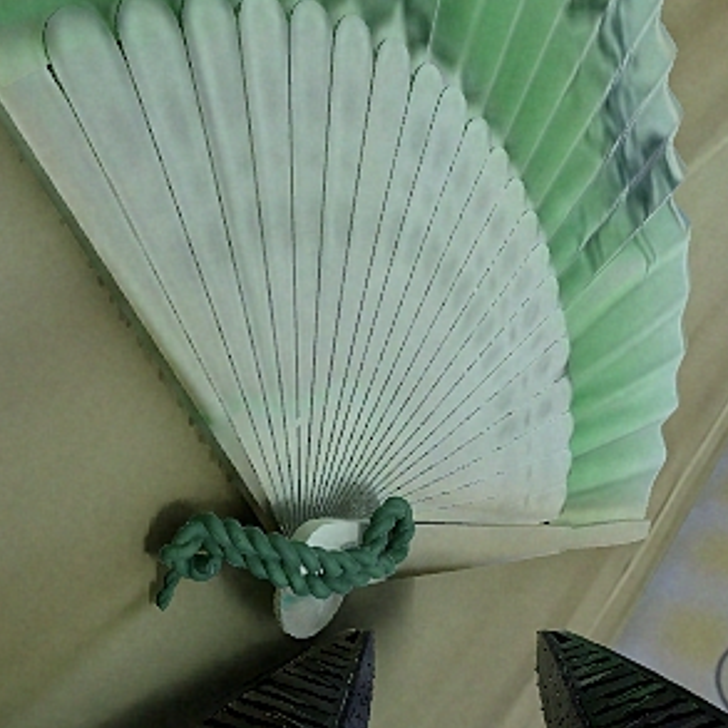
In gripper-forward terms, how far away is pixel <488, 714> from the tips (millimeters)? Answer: 50
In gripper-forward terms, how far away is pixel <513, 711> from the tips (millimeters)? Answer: 61
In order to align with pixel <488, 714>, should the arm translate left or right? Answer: right
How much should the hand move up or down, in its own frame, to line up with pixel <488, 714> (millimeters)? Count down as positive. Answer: 57
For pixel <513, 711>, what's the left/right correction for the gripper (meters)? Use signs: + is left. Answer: -0.019
